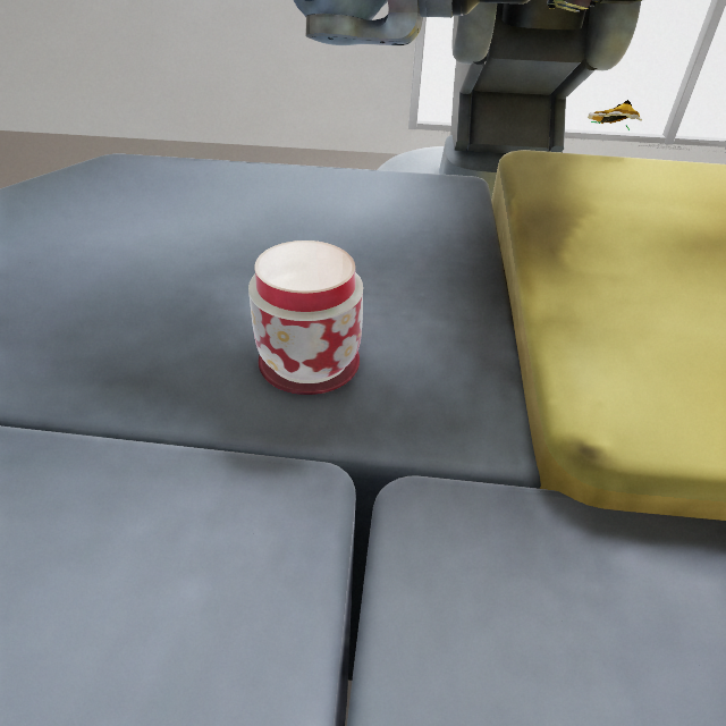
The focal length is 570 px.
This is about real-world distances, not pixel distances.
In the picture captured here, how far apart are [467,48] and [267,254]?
25.86 inches

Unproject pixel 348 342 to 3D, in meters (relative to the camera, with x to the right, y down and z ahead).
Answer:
(-0.011, -0.017, 0.451)

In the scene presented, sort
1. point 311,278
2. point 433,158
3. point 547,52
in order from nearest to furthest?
point 311,278
point 547,52
point 433,158

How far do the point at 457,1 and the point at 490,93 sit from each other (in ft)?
2.276

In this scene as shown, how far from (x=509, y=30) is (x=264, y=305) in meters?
0.772

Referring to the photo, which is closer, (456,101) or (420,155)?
(456,101)

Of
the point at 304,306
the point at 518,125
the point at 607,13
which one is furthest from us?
the point at 518,125

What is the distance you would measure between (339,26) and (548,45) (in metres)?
0.584

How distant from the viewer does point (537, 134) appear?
1.096 m

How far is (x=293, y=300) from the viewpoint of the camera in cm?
41.5

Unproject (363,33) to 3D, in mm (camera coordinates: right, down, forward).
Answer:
(1, -292, 501)

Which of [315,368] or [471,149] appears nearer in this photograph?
[315,368]

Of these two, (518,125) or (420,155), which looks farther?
(420,155)

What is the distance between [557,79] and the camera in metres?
1.015

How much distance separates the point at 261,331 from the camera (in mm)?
443

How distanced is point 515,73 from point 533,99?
5.07 inches

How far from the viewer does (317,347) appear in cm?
43.6

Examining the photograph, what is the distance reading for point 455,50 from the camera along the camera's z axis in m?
0.921

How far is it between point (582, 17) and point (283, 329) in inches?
30.80

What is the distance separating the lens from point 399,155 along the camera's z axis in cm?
133.3

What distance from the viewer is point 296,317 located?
418 mm

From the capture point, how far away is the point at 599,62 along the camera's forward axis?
0.909m

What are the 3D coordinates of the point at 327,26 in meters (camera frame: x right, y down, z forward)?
(-0.031, -0.294, 0.494)
